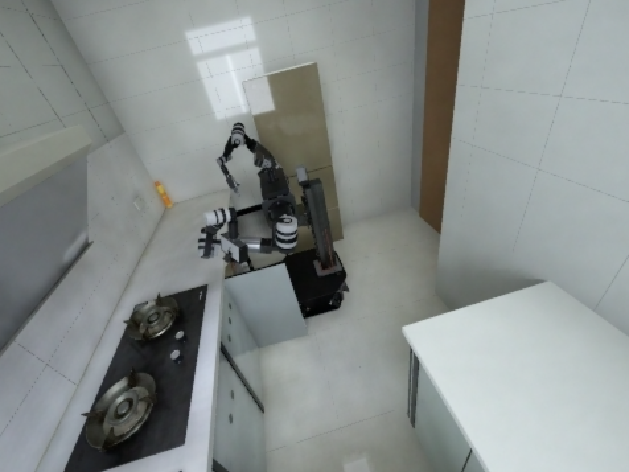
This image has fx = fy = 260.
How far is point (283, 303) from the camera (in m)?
1.699
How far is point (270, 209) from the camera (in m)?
1.462
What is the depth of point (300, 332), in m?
1.885
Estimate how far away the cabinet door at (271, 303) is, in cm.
167.7
